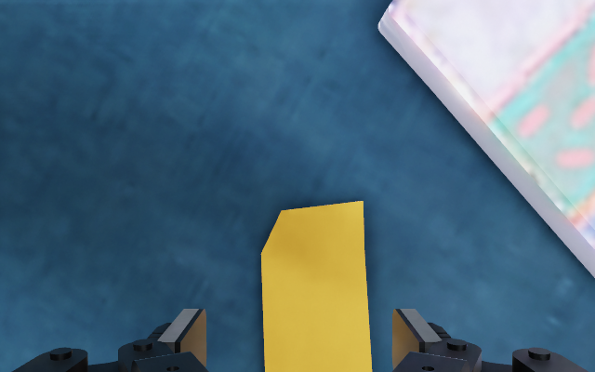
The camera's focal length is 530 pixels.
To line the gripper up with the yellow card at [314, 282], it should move 0.7 centimeters right and 0.4 centimeters up.
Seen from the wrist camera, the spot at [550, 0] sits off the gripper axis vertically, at 12.5 centimeters up.
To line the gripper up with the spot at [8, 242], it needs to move 13.6 centimeters left.
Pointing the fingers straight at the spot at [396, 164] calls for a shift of 4.6 centimeters right and 5.9 centimeters up.
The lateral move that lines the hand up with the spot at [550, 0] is 10.1 centimeters right.
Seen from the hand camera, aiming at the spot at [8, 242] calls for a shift up.
